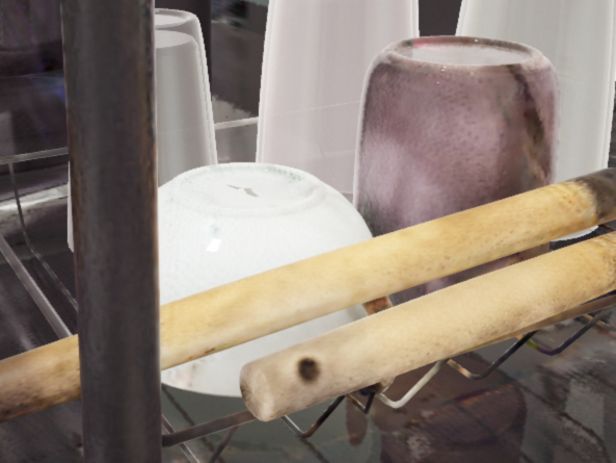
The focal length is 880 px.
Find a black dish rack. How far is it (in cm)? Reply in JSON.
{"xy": [105, 189], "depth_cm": 16.0}
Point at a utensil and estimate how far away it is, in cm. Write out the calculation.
Pixel: (274, 297)
Endpoints: (377, 236), (395, 292)
Span in the image = √((395 - 377)² + (292 - 236)²) = 59 px
True span ≈ 1.6 cm
Depth = focal length × true span / span in the image = 880 × 1.6 / 59 = 23.9 cm
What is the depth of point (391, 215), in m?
0.306
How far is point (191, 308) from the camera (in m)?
0.226
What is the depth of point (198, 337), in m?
0.224
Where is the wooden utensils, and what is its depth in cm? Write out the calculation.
Pixel: (427, 339)
Endpoints: (422, 296), (444, 357)
Span in the image = √((444 - 422)² + (357 - 296)²) = 65 px
True span ≈ 1.6 cm
Depth = focal length × true span / span in the image = 880 × 1.6 / 65 = 21.7 cm
